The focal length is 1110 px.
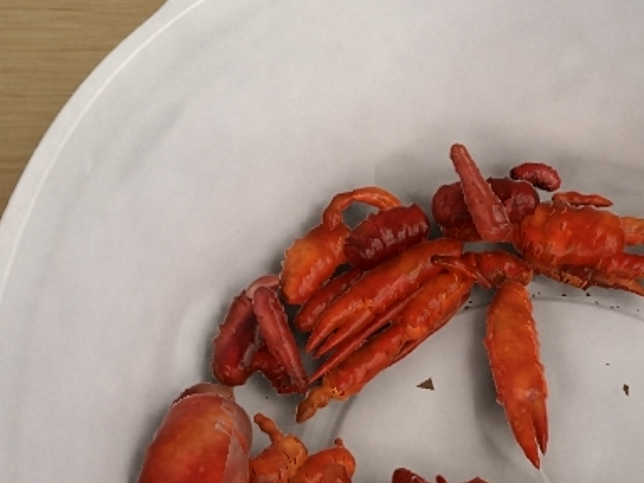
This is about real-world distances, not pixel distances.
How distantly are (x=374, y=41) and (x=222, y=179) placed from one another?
49 millimetres

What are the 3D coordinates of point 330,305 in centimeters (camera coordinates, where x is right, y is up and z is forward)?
(0.2, -1.6, 28.1)

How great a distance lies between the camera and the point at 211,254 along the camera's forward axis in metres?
0.277

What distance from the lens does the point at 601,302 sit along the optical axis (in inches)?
11.55

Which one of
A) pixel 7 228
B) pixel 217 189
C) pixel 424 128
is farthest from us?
pixel 424 128

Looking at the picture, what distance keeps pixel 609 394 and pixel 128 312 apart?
0.120m

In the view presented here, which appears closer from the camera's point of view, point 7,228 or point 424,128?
point 7,228

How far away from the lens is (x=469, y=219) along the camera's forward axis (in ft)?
0.955

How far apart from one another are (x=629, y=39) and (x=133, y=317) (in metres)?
0.141

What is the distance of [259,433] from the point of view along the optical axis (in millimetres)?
275

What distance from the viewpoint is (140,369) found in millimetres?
259

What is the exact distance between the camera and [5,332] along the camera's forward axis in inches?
7.47

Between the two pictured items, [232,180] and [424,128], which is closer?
[232,180]

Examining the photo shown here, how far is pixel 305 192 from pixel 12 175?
0.090 metres

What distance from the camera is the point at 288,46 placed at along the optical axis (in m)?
0.254

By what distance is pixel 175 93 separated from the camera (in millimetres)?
236

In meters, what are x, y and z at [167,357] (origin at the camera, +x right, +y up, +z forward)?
(-0.037, -0.028, 0.272)

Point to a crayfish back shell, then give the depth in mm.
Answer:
[195,482], 237 mm
